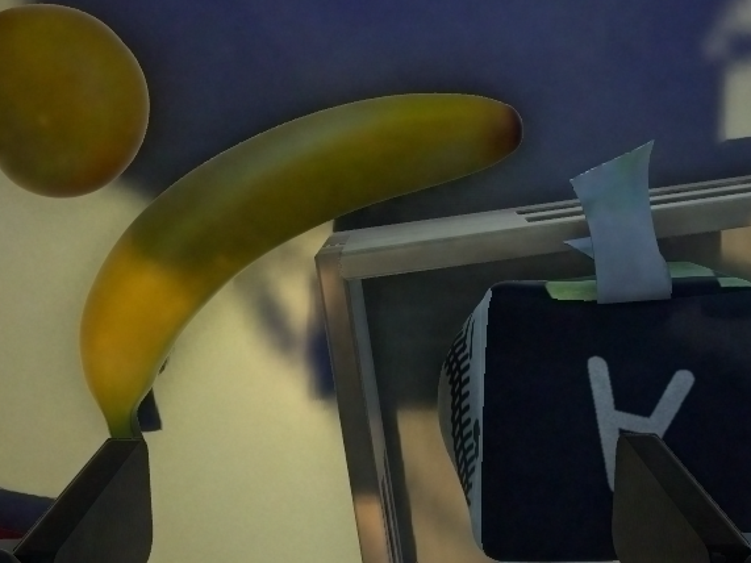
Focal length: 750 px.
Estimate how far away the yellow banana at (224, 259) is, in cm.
24.8
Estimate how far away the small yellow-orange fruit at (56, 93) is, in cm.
22.5
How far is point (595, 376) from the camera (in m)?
0.192
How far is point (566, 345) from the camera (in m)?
0.191
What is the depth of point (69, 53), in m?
0.218
